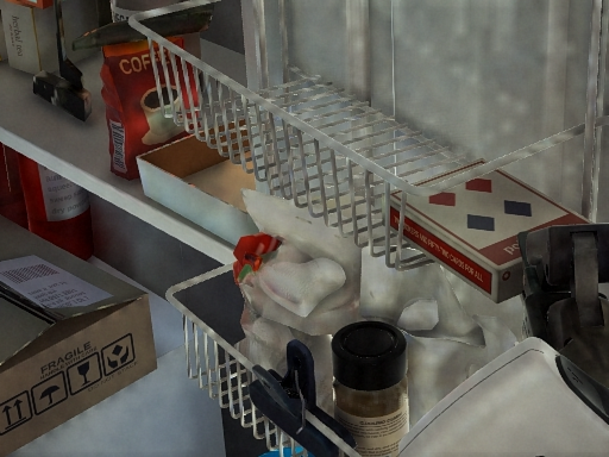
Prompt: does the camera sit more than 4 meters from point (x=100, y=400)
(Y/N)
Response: N

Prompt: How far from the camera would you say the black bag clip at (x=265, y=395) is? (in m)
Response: 0.83 meters

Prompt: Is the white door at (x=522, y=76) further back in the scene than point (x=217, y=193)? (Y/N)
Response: N

